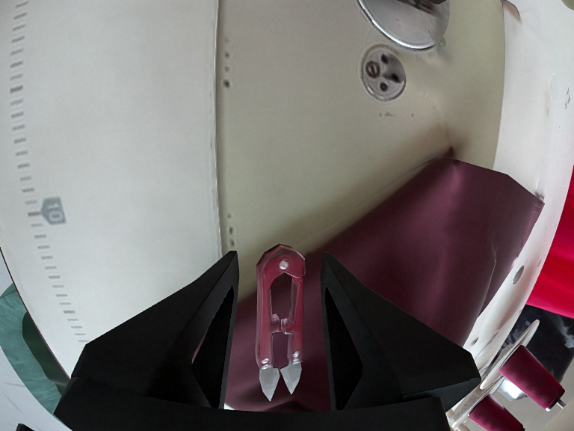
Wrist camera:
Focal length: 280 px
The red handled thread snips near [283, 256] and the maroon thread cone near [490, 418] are 48.0 cm apart.
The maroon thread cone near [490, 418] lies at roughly 27.5 cm from the camera.
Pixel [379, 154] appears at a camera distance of 12.0 cm.
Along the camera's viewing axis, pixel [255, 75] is 9.1 cm out.
